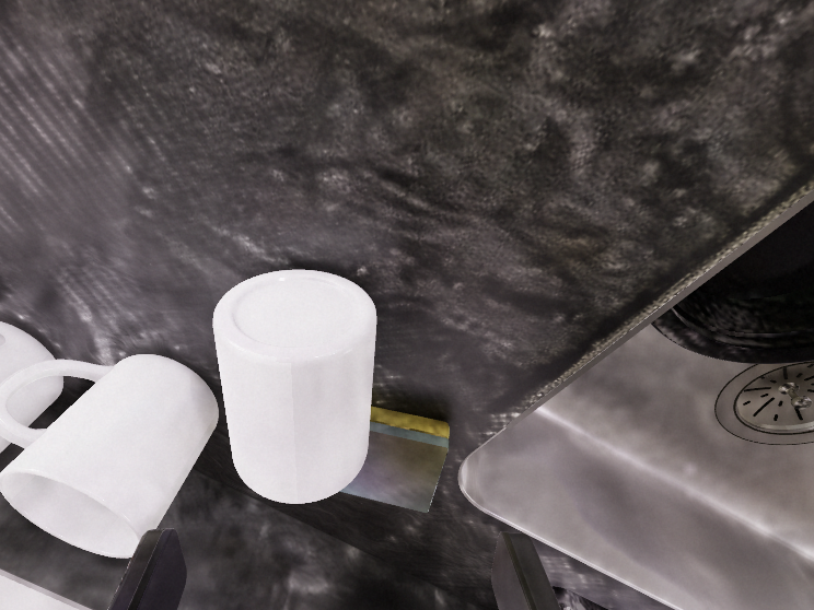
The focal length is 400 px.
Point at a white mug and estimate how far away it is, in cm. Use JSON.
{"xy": [310, 418], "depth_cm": 15.5}
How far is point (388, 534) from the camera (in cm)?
31.9
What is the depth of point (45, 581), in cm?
24.7
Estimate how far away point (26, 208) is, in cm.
21.3
